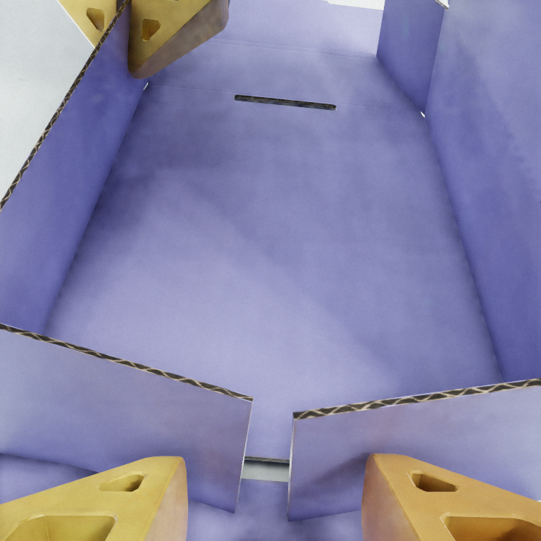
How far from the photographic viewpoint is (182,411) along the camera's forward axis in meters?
0.086

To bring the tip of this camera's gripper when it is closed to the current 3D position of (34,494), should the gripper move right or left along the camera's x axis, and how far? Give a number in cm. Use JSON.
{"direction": "left", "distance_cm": 3.0}

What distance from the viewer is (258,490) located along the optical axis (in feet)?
0.358

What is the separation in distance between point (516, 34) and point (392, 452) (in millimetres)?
97

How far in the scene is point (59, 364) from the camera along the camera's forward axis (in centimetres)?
8.6

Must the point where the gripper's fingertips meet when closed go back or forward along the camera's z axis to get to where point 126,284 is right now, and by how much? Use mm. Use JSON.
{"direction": "forward", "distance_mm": 49}

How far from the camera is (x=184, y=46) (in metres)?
0.194

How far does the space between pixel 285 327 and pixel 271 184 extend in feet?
0.183

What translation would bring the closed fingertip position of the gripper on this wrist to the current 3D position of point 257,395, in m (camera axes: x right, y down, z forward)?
(-0.004, -0.008, 0.029)

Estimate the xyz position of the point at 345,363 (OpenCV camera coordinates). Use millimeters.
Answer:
(16, 20, 132)

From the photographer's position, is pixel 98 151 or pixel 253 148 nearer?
pixel 98 151

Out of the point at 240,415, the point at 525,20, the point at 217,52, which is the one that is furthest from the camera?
the point at 217,52

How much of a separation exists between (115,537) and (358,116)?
177mm

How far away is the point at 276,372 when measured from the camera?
0.129m

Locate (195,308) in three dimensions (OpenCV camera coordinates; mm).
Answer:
(-17, 9, 140)

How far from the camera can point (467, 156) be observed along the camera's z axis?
0.164 m

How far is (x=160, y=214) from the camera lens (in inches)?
6.46

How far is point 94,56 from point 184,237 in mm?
49

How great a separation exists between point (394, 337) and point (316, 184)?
6.0 centimetres

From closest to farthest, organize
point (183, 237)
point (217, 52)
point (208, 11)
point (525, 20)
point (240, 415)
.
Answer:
point (240, 415)
point (525, 20)
point (183, 237)
point (208, 11)
point (217, 52)

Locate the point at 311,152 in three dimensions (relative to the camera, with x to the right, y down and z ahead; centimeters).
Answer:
(1.3, -3.8, 19.4)

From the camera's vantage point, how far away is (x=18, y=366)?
89 mm

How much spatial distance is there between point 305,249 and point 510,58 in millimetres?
66

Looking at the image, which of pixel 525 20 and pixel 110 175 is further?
pixel 110 175

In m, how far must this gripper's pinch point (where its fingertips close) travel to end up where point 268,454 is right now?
0.020

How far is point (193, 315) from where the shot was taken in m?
0.139

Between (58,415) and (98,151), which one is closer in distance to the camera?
(58,415)
